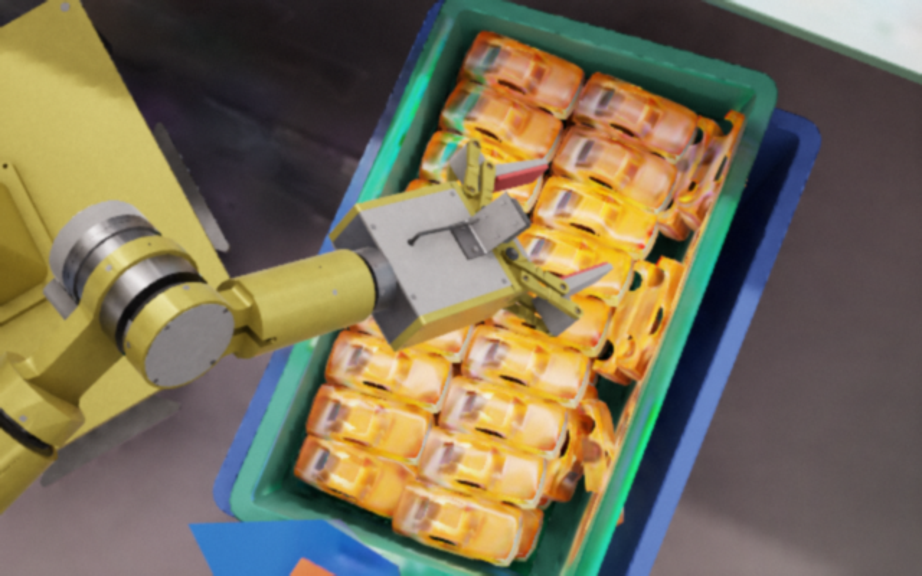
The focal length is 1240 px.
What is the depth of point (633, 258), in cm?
124.2
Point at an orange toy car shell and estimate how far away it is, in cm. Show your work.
Position in the image: (507, 114)
Edges: (493, 145), (512, 97)
Span in the image = √((512 − 493)² + (145 − 97)²) = 52 px
Real span ≈ 5.3 cm
Distance from the camera = focal length × real span ÷ span in the image = 1240 × 5.3 ÷ 52 = 126.4 cm
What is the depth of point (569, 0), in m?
1.778
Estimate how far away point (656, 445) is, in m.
1.470
